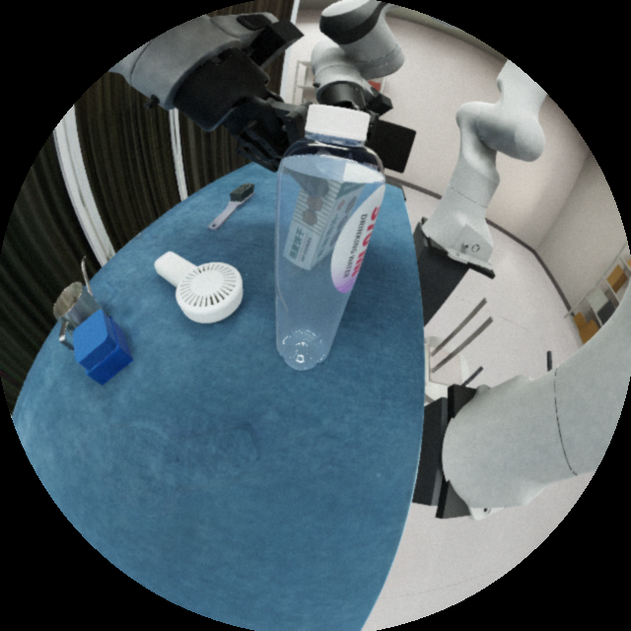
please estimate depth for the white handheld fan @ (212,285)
Around 0.256 meters.
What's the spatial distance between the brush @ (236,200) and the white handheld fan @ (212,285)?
They're about 0.315 meters apart.
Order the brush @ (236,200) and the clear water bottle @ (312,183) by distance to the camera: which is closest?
Looks like the clear water bottle.
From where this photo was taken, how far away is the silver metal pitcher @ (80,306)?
About 0.170 meters from the camera.
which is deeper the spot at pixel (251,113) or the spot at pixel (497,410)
The spot at pixel (497,410), it's more distant.
